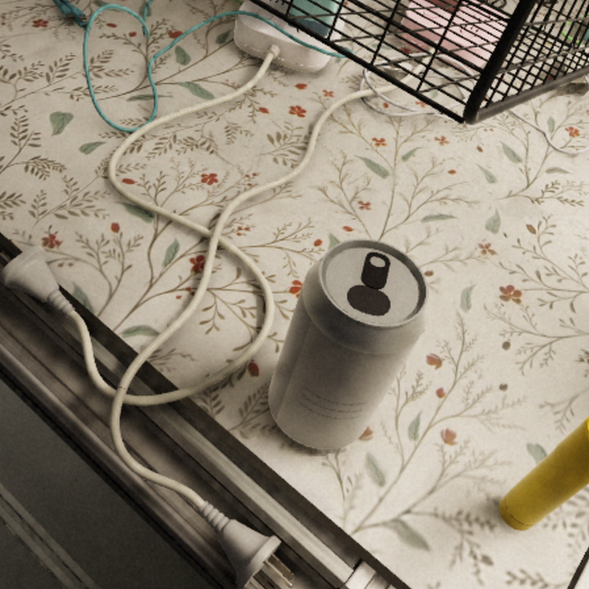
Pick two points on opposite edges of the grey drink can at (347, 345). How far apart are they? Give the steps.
True size ≈ 6.3 cm
Opposite edges: (292, 317), (399, 371)
Size in pixels = √((399 − 292)² + (371 − 317)²) = 120 px
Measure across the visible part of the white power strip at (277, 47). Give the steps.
True size ≈ 9.1 cm
Opposite edges: (235, 26), (320, 69)
Size in pixels = √((320 − 235)² + (69 − 26)²) = 95 px
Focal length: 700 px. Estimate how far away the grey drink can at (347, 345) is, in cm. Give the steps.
Depth = focal length × true size ÷ size in pixels = 700 × 6.3 ÷ 120 = 36.8 cm
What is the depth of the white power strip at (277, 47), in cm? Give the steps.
Depth = focal length × true size ÷ size in pixels = 700 × 9.1 ÷ 95 = 67.1 cm
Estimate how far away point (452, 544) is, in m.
0.404
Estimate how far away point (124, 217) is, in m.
0.523
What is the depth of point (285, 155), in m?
0.598
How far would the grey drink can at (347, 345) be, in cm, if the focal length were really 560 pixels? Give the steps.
Depth = focal length × true size ÷ size in pixels = 560 × 6.3 ÷ 120 = 29.4 cm
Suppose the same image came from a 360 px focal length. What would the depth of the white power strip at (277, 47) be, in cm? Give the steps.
Depth = focal length × true size ÷ size in pixels = 360 × 9.1 ÷ 95 = 34.5 cm
